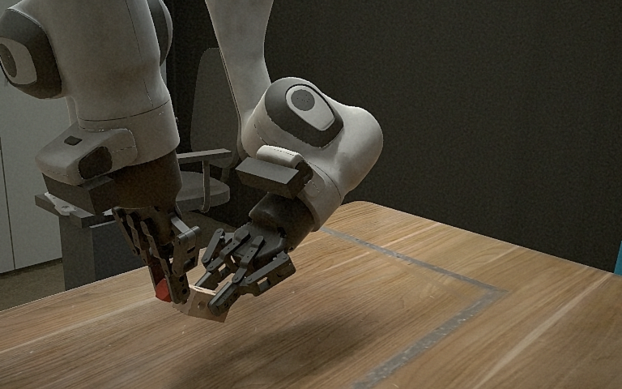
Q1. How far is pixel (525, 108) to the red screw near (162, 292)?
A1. 1925 mm

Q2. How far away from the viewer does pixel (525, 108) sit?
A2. 2266 mm

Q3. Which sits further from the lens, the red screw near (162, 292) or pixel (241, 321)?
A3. pixel (241, 321)

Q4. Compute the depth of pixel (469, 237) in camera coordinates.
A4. 1203 mm

